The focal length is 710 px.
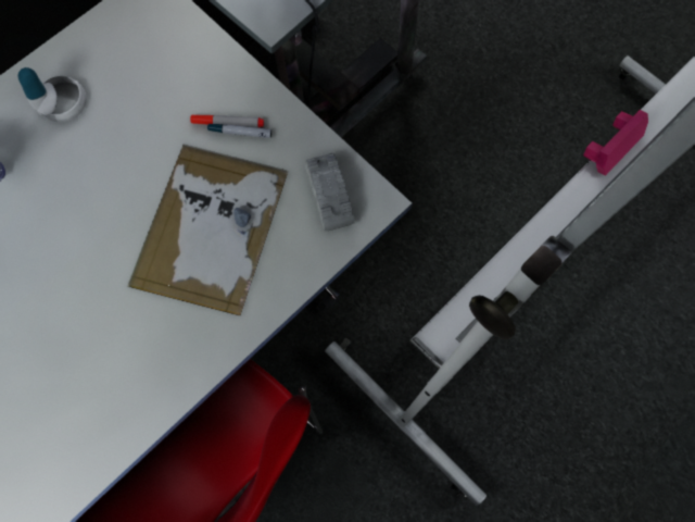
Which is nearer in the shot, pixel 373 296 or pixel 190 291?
pixel 190 291

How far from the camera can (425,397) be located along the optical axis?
4.302 ft

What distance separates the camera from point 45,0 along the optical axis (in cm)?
231.0

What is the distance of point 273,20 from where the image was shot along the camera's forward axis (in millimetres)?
1421

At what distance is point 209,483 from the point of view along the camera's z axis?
1472mm

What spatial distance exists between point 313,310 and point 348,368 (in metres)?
0.231

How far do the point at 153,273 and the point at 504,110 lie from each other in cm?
135.7

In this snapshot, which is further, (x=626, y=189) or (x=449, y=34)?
(x=449, y=34)

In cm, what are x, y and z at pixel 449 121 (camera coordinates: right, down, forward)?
(31.5, -43.3, 220.2)

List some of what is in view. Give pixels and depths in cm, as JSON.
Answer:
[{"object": "marker", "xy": [239, 131], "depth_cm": 134.5}, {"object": "grey whiteboard eraser", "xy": [320, 175], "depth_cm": 128.0}, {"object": "whiteboard stand", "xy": [664, 135], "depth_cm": 44.2}, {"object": "board", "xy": [206, 270], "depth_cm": 127.3}, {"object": "pink holder", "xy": [631, 133], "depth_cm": 138.9}]

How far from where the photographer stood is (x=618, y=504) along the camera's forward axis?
1.864 metres

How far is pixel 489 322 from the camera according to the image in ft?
2.113

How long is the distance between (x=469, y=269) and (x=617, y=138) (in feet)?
2.443

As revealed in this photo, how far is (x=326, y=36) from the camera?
228.8 cm

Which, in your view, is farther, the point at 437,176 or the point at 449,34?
the point at 449,34

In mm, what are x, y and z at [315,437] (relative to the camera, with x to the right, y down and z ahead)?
(-86, 473, 1901)

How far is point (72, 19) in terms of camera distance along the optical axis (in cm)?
229.0

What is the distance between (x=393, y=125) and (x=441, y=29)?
38.5 centimetres
